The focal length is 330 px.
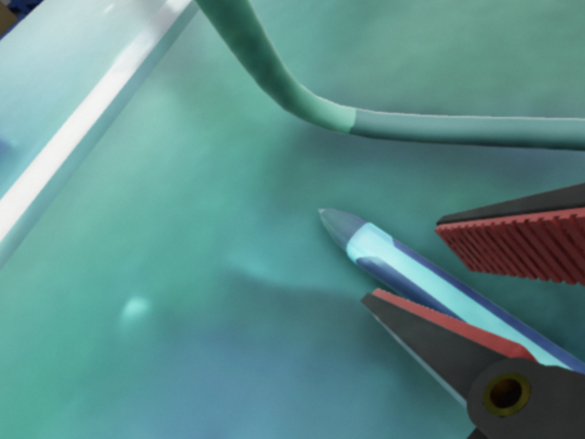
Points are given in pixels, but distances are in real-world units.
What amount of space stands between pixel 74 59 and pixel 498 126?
1.478 ft

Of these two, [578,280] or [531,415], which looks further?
[578,280]

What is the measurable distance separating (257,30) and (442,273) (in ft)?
0.353

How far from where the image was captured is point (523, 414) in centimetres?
3.2

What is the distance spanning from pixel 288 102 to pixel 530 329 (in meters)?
0.109

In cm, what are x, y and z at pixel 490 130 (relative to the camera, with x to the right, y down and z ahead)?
(5.6, -2.5, 8.8)

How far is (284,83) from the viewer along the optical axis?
0.268 feet

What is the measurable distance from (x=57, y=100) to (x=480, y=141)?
397 millimetres

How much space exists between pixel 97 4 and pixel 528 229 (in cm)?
57.0

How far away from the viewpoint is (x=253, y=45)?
66mm

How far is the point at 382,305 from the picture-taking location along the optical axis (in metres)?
0.096

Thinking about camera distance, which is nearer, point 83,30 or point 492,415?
point 492,415

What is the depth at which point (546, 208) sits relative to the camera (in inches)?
2.75

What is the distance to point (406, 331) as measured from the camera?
0.243 ft

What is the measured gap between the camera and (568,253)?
70 millimetres

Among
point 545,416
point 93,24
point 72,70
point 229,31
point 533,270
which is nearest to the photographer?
point 545,416

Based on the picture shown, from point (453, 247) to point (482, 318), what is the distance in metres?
0.027

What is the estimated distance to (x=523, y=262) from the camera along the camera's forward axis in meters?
0.087

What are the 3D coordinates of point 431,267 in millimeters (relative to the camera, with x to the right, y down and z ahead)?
(58, 20, 129)

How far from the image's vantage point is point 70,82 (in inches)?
14.53

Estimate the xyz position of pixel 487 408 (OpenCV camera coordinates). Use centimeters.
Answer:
(2.3, 2.3, 3.6)

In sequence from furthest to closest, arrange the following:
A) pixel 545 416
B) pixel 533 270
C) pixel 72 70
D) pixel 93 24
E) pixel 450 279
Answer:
pixel 93 24
pixel 72 70
pixel 450 279
pixel 533 270
pixel 545 416

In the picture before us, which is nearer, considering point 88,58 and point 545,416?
point 545,416
